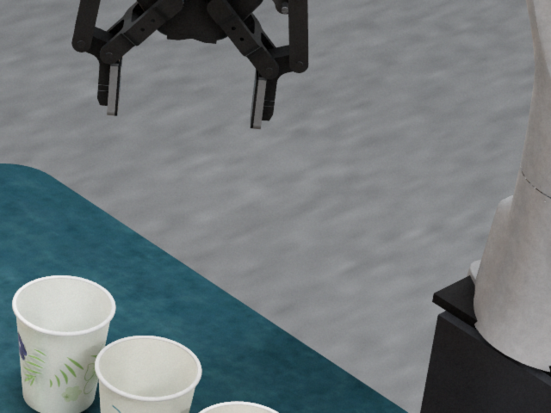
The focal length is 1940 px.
Identify the one closer to the camera: the spot at pixel <46, 182> or the white paper cup at <66, 357>. Answer in a sentence. Answer: When the spot at pixel <46, 182> and the white paper cup at <66, 357> are compared by distance to the camera, the closer is the white paper cup at <66, 357>.
Is the spot at pixel <35, 120> more remote from the camera than the spot at pixel <283, 58>? Write 1 for yes and 0 for no. Answer: 1
Is the spot at pixel <365, 268> more than 6 ft from where the picture was taken? Write 1 for yes and 0 for no. Answer: 1
The white paper cup at <66, 357> and the spot at pixel <35, 309>: distance? Answer in a sentence. Answer: Taking depth into account, the white paper cup at <66, 357> and the spot at pixel <35, 309> are 0.2 ft apart.
If I drew a straight line from the spot at pixel <283, 58> to the spot at pixel <35, 120>, how long would it be? Answer in a sentence. Answer: Taking depth into account, the spot at pixel <283, 58> and the spot at pixel <35, 120> are 6.7 ft apart.
What's the depth of the spot at pixel <35, 309> in this frame? Answer in a sentence. Answer: Seen from the camera, the spot at pixel <35, 309> lies at a depth of 4.6 ft.
What distance separates the spot at pixel <275, 359> from the camera? Tell me briefly. Answer: The depth of the spot at pixel <275, 359> is 4.9 ft.
What's the z-distance of the spot at pixel <202, 303> from the camera? Answer in a sentence. Answer: From the viewpoint of this photo, the spot at pixel <202, 303> is 5.1 ft away.
